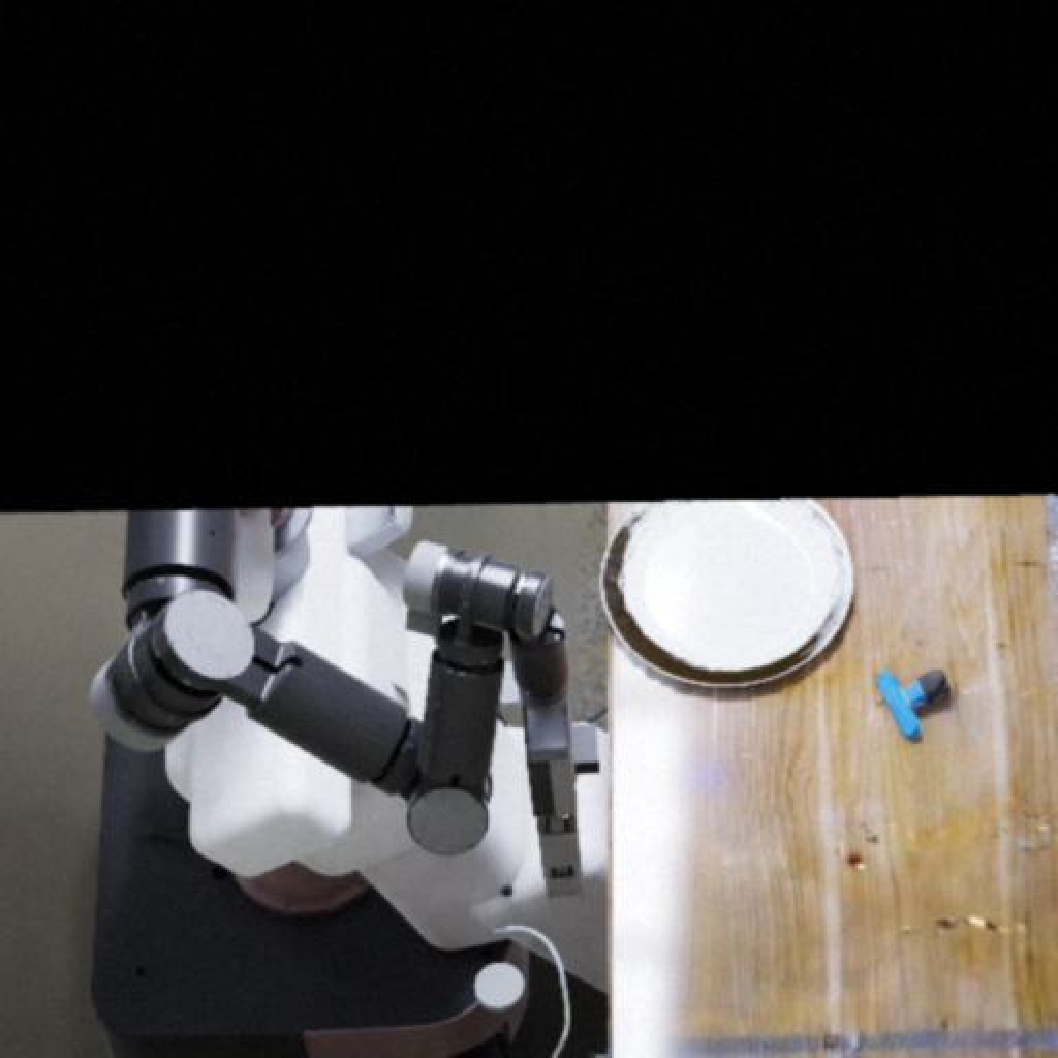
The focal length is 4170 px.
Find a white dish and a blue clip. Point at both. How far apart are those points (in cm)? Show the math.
White dish: at (759, 623), depth ≈ 429.9 cm
Blue clip: at (914, 695), depth ≈ 422.1 cm
Gap across the image ≈ 16.9 cm
Depth gap = 429.9 − 422.1 = 7.8 cm
Total distance = √(gap across the image² + depth gap²) = √(16.9² + 7.8²) = 18.6 cm
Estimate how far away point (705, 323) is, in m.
2.556
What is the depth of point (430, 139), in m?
2.646
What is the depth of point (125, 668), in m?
3.762
